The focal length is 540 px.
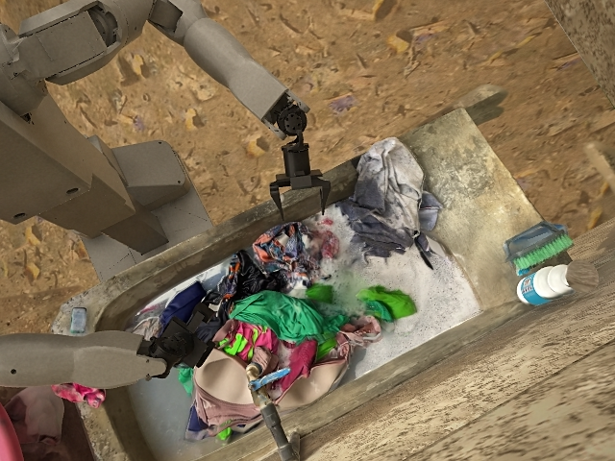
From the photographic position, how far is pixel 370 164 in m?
1.366

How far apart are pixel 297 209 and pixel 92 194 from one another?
1.705 ft

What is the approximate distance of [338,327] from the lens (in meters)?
1.352

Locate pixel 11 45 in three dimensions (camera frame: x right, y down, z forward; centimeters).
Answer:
(-47.3, -29.5, 86.5)

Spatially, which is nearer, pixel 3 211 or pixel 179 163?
pixel 3 211

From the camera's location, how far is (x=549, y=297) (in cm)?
117.9

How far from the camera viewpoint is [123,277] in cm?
132.8

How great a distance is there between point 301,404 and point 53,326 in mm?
628

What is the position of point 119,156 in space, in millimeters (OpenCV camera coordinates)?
(-707, -280, 2037)

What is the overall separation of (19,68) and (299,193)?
0.696 m

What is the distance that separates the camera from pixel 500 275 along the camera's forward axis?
1.350 meters

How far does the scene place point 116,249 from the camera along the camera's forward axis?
86.29 inches

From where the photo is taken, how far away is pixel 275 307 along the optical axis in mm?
1330

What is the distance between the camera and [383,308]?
1379 millimetres

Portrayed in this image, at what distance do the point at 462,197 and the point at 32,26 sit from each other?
1.013 metres

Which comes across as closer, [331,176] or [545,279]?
[545,279]
